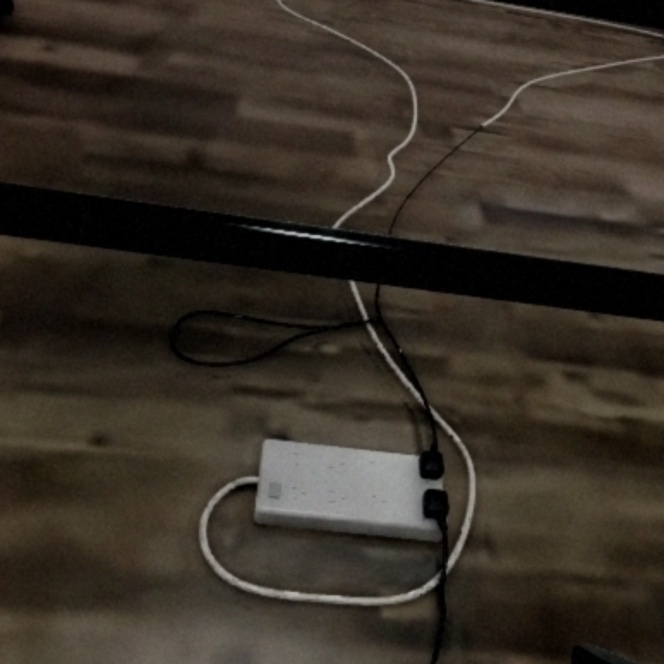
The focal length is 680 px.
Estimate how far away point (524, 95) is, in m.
1.606
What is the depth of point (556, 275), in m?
0.421
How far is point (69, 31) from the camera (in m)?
1.468
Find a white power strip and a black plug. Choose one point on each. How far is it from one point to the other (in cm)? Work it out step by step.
White power strip: at (352, 474), depth ≈ 73.5 cm
Black plug: at (428, 467), depth ≈ 73.1 cm
Offset across the image ≈ 8.2 cm
Depth offset = 73.5 − 73.1 = 0.4 cm
Straight-line distance = √(offset across the image² + depth offset²) = √(8.2² + 0.4²) = 8.2 cm
